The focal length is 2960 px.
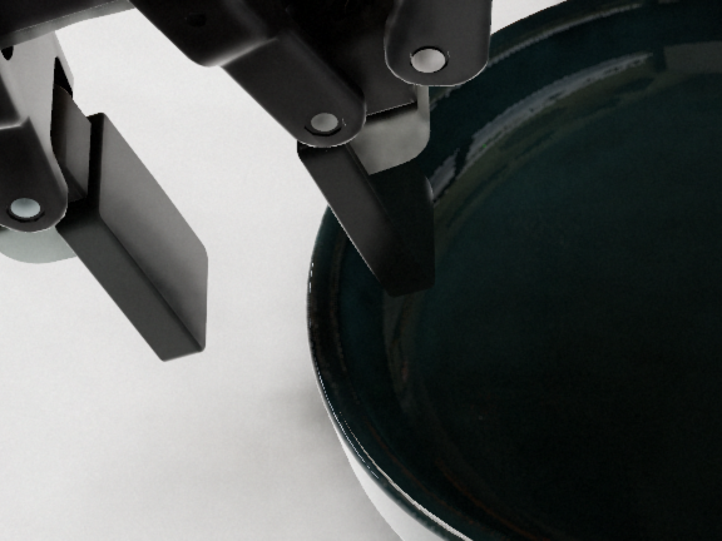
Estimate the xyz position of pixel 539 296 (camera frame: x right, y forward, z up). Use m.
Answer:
(0.029, 0.485, -0.004)

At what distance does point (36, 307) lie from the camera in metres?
0.508

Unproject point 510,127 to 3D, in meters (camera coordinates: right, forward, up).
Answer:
(0.025, 0.502, 0.024)

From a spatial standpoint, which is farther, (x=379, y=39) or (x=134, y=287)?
(x=134, y=287)

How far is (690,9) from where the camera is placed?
0.500 metres

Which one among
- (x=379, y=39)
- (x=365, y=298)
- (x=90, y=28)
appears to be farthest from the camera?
(x=90, y=28)

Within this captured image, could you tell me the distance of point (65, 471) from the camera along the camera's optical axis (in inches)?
19.09

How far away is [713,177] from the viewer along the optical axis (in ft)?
1.626

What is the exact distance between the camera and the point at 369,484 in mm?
451

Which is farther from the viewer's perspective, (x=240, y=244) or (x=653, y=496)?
(x=240, y=244)

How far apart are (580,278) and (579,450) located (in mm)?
35

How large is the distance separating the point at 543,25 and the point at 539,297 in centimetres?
4.8

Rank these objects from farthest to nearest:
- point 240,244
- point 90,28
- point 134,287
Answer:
point 90,28 → point 240,244 → point 134,287

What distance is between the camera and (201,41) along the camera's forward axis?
0.394 metres

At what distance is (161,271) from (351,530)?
0.176ft

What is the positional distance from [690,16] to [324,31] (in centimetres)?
10.7

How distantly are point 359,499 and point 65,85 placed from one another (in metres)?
0.084

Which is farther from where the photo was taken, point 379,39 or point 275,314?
point 275,314

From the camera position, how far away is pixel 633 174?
498 millimetres

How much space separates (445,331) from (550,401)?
0.076 ft

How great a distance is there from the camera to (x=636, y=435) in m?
0.464

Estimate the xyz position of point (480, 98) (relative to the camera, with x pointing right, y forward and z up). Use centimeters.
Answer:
(2.0, 49.8, 2.9)

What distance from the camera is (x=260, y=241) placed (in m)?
0.510
